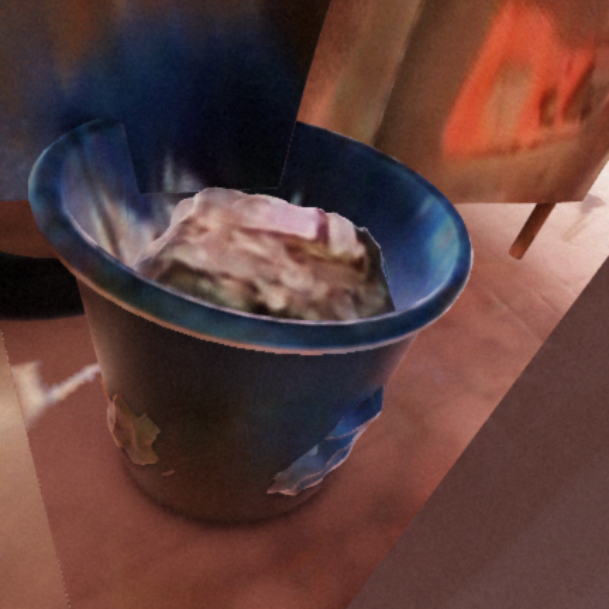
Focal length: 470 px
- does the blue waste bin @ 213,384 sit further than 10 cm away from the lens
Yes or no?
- yes
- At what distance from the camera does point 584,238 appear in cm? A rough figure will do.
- approx. 100 cm
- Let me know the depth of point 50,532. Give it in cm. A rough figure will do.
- approx. 42 cm
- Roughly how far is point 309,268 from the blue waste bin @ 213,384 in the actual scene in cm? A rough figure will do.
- approx. 12 cm
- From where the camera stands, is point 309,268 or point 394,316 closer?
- point 394,316
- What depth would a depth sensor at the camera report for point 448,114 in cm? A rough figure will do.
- approx. 46 cm
